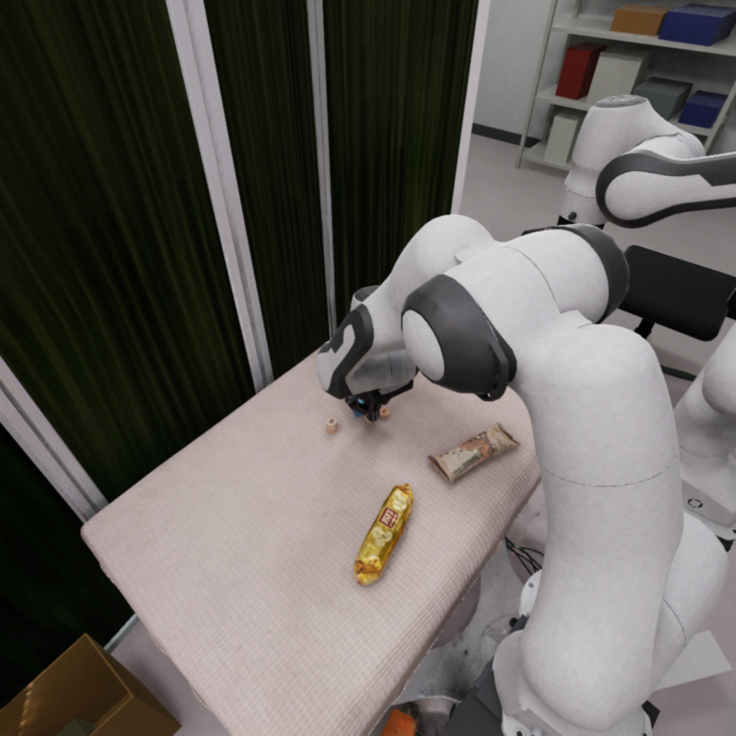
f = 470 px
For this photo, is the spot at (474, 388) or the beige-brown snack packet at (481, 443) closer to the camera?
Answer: That would be the spot at (474, 388).
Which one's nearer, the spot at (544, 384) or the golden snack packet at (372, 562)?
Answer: The nearer one is the spot at (544, 384).
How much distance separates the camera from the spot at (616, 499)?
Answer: That's 36.5 centimeters.
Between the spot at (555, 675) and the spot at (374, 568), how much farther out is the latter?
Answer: Approximately 39.7 centimeters.
